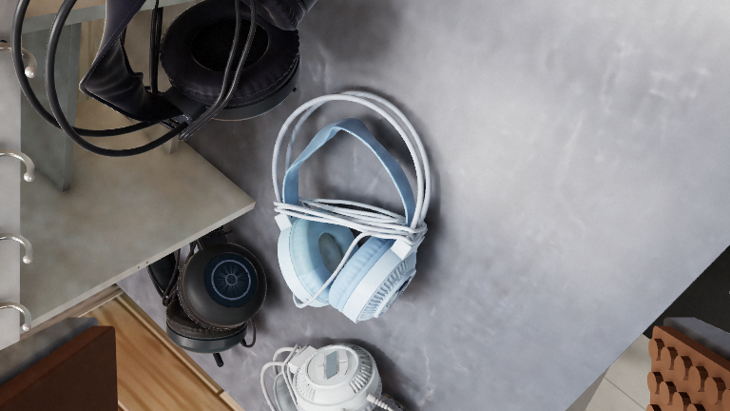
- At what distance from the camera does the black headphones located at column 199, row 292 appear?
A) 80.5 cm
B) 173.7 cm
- A
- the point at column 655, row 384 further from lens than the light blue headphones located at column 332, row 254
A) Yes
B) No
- B
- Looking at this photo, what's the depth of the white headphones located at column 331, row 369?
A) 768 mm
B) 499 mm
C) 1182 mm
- A
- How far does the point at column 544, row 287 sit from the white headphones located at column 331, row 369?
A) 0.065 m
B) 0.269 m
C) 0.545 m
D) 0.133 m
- B
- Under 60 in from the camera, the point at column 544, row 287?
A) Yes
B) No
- A
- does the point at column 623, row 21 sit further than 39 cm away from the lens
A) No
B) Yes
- B
